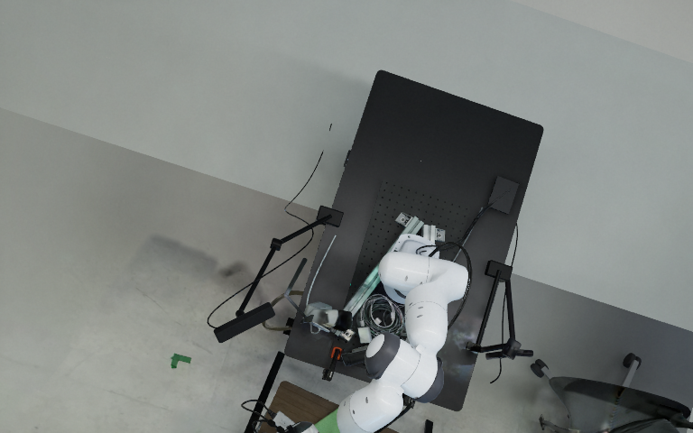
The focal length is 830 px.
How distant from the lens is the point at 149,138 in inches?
133.75

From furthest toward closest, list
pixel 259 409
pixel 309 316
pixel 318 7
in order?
pixel 318 7
pixel 259 409
pixel 309 316

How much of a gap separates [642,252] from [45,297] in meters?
2.477

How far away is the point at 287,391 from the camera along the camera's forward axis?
2.638m

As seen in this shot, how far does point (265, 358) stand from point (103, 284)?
0.710 metres

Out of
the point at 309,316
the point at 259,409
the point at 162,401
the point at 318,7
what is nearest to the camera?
the point at 309,316

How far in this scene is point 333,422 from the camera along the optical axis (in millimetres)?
2631

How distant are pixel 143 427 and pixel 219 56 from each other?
1.533 metres

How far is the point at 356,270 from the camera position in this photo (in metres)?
2.685

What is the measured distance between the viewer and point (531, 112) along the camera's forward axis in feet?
11.781

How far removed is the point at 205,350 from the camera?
3316 mm

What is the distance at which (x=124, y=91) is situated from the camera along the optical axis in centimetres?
341.0

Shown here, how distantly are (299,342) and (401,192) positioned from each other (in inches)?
23.26

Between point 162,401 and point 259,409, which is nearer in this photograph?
point 259,409

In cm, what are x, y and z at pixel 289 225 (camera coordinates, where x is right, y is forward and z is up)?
(-23.5, 341.5, -3.9)

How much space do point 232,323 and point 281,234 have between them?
113.3 centimetres

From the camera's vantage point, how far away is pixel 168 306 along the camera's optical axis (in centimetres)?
332.2

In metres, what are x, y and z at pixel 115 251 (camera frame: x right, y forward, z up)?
(-0.923, 3.326, -0.139)

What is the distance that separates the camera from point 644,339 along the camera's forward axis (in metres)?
3.520

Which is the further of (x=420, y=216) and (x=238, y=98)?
(x=238, y=98)

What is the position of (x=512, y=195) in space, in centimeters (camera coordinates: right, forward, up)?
(55.4, 276.7, 7.1)

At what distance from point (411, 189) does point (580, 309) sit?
118.9 cm

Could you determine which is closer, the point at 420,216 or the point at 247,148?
the point at 420,216
